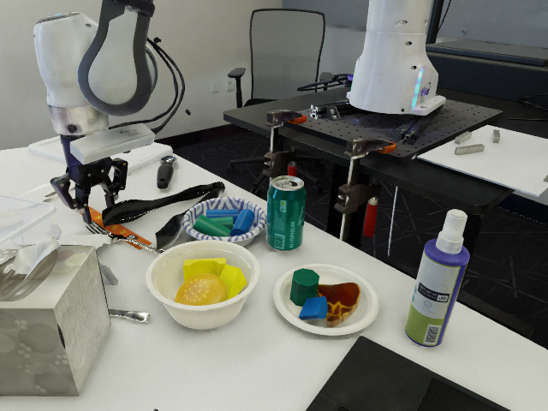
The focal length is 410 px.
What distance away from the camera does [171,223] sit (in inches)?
27.48

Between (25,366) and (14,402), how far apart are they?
5.3cm

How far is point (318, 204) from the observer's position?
8.099 feet

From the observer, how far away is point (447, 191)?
0.60 m

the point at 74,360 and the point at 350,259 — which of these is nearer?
the point at 74,360

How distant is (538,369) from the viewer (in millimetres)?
508

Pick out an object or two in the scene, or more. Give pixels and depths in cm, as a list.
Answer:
- white board [511,163]: 68.8 cm
- green soda can [278,206]: 66.3 cm
- spray bottle [431,310]: 50.3 cm
- yellow block [237,279]: 57.0 cm
- white bowl [163,273]: 58.5 cm

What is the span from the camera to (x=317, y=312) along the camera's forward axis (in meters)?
0.54

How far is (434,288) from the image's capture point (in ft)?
1.60

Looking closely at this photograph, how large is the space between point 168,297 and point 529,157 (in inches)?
25.46

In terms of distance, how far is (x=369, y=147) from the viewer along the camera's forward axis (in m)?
0.68

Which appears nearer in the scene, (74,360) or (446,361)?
(74,360)

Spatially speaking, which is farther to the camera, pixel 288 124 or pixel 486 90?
pixel 486 90

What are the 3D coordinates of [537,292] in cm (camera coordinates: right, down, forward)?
(116.0, 38.3, 180.8)

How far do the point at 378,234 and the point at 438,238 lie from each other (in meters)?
1.75

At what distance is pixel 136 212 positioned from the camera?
789 millimetres

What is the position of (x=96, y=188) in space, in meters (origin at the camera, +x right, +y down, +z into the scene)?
(-0.390, -0.037, 0.902)

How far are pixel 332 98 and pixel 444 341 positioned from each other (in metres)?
0.71
